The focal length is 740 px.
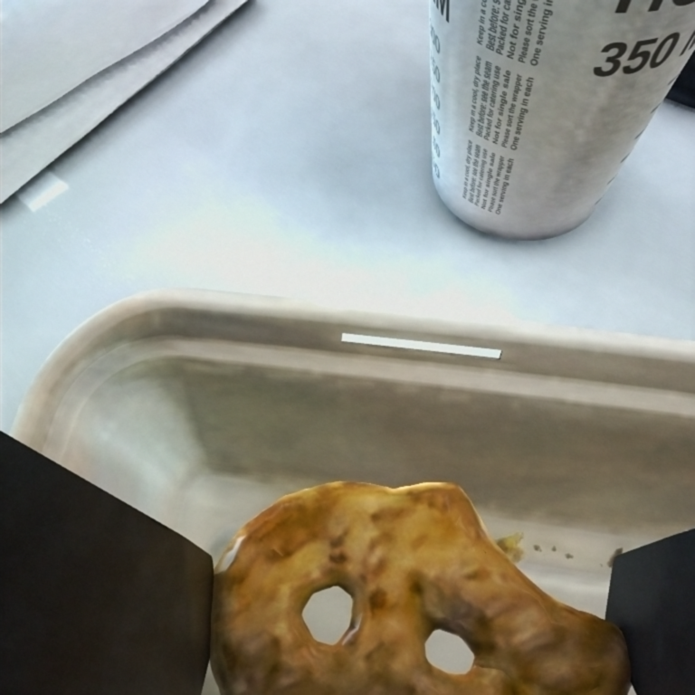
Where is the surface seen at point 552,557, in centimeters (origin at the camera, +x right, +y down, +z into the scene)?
(4.9, 5.0, 17.5)

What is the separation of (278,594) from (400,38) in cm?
26.0

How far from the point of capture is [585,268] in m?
0.241

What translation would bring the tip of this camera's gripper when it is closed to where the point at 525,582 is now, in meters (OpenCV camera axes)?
(0.015, -0.002, -0.003)

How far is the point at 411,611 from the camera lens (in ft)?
0.320

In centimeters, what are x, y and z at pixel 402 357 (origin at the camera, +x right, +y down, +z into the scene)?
(1.1, 0.2, 15.5)

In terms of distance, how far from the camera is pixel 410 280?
0.782 ft

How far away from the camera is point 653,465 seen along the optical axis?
161 millimetres

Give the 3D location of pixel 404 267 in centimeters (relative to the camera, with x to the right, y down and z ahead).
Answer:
(1.9, -2.6, 24.1)

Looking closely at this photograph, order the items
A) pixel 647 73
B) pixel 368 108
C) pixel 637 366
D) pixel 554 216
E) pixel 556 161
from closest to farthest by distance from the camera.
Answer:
pixel 637 366, pixel 647 73, pixel 556 161, pixel 554 216, pixel 368 108

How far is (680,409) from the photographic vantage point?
150 mm

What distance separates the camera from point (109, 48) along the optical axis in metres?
0.274

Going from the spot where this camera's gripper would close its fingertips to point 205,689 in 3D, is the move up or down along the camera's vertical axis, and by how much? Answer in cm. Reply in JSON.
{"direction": "down", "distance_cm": 4.3}

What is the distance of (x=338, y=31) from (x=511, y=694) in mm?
273

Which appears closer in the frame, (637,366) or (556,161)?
(637,366)

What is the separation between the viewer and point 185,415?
0.171 metres

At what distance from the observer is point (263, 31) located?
0.303 meters

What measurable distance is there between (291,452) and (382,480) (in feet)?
0.075

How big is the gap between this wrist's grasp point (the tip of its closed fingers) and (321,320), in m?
0.065

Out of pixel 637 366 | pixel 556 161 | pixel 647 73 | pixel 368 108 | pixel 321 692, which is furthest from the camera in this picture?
pixel 368 108

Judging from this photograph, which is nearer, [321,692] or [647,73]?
[321,692]

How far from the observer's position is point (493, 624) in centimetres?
9.6

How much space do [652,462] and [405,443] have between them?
0.176 ft

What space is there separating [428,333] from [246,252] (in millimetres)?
110

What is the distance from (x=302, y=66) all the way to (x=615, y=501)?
0.678 feet

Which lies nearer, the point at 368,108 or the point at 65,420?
the point at 65,420

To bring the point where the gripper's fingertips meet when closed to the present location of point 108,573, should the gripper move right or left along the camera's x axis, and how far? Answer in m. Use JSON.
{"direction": "left", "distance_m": 0.028}
